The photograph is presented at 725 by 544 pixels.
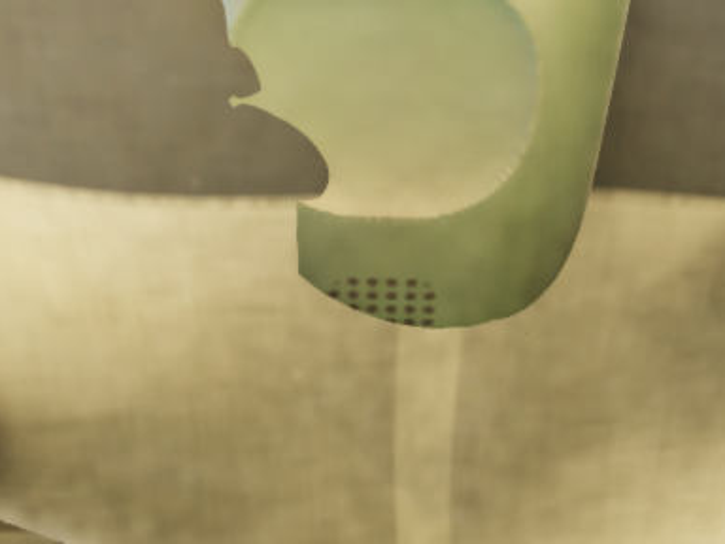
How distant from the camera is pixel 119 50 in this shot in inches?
3.33

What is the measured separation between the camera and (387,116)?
91 millimetres

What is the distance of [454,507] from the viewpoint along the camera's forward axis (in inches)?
4.80

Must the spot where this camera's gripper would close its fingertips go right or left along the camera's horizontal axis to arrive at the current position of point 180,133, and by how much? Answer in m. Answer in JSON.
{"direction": "left", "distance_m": 0.023}

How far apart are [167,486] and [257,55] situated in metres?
0.051

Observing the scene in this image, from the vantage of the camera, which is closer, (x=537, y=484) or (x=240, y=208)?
(x=240, y=208)

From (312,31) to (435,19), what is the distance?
0.011 meters

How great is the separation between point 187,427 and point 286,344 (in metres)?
0.014

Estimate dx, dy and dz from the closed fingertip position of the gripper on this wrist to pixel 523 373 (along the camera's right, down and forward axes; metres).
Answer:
(0.014, 0.008, 0.012)

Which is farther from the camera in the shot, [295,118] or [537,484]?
[537,484]

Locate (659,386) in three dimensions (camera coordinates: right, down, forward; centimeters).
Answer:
(3.8, 1.5, 12.1)

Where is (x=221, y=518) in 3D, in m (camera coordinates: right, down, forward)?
(-0.017, 0.029, 0.114)

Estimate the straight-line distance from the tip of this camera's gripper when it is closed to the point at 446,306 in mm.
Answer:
7

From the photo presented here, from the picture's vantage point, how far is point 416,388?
11.3 centimetres

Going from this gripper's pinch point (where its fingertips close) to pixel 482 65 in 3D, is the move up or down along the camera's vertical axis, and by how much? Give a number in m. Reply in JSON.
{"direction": "up", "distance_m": 0.023}

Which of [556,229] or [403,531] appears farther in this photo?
[403,531]

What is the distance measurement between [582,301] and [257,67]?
0.047 m

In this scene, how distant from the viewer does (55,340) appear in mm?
101

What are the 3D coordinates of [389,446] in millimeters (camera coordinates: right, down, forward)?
(3, 21, 117)

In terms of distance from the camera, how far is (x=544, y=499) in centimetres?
12.4

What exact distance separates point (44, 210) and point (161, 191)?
0.012 meters

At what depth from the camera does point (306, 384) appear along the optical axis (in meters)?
0.110

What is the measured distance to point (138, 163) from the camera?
9.3 centimetres

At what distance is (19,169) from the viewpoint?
93mm
